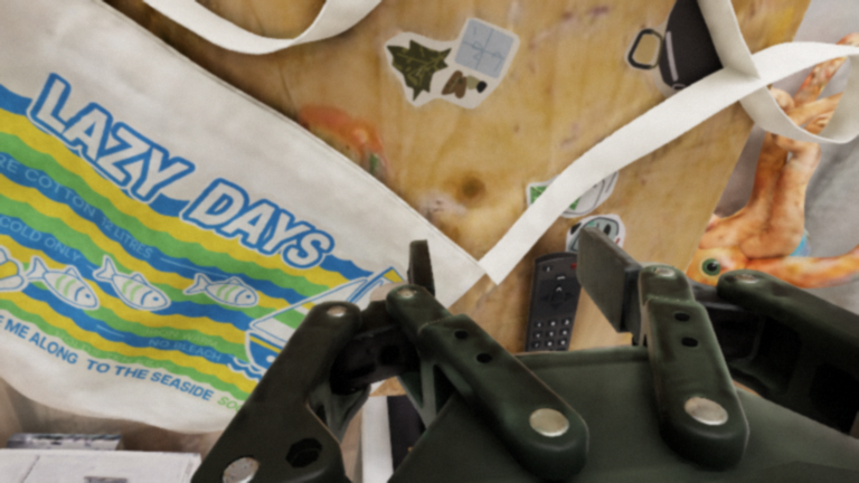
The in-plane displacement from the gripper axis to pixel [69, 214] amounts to 237mm left and 16mm down.
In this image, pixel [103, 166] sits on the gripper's left.
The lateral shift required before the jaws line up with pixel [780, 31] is 181mm right.
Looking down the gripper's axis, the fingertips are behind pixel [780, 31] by 123mm.
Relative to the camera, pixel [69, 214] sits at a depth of 266mm.
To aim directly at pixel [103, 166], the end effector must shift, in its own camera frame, up.
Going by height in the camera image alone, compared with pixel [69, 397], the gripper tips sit higher.
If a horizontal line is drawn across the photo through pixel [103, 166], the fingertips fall below it.
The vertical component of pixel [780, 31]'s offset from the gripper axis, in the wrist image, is 85mm up.
